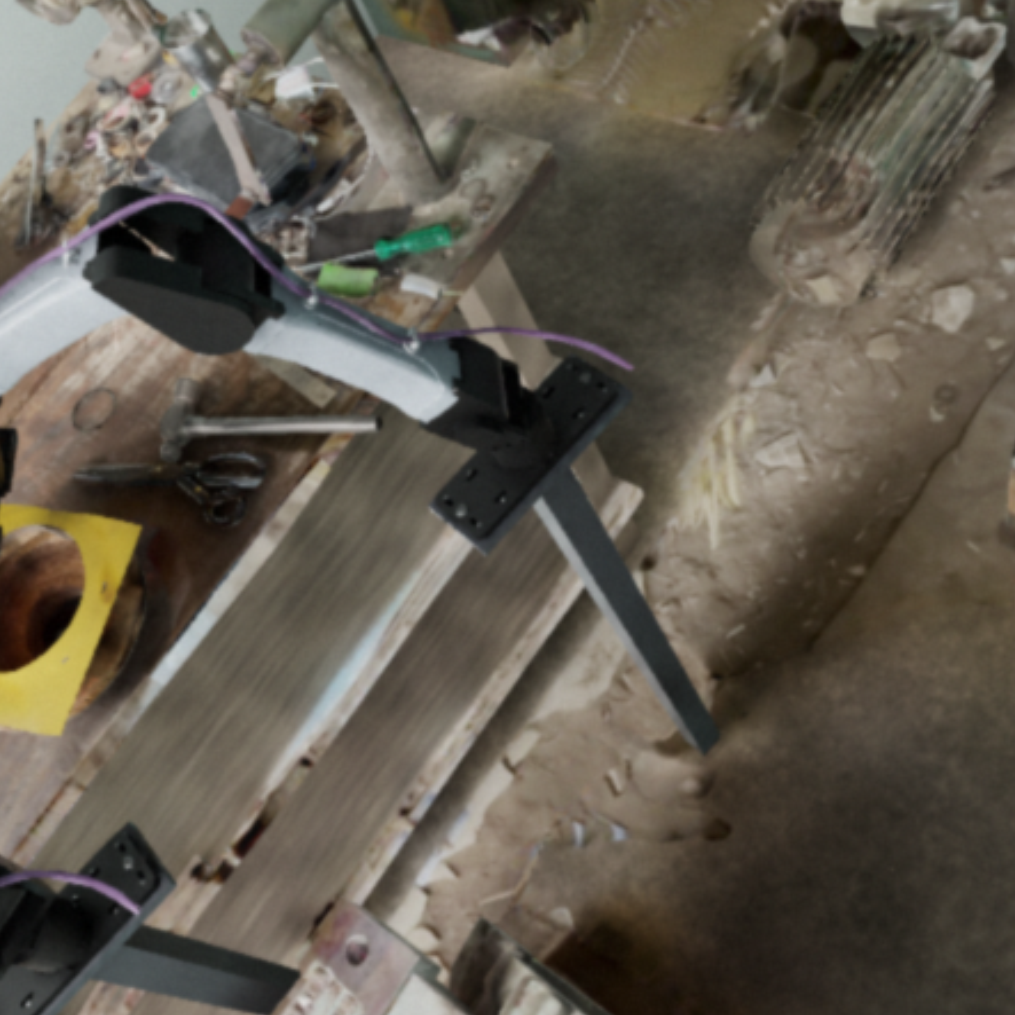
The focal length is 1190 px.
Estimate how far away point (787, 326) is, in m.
2.251
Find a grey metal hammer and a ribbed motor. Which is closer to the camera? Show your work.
Grey metal hammer: pixel (182, 429), depth ≈ 132.4 cm
Ribbed motor: pixel (839, 202), depth ≈ 206.2 cm
Comparison: 132.4 < 206.2
Closer to the camera: grey metal hammer
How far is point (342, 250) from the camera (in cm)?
137.9
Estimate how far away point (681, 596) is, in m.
2.060
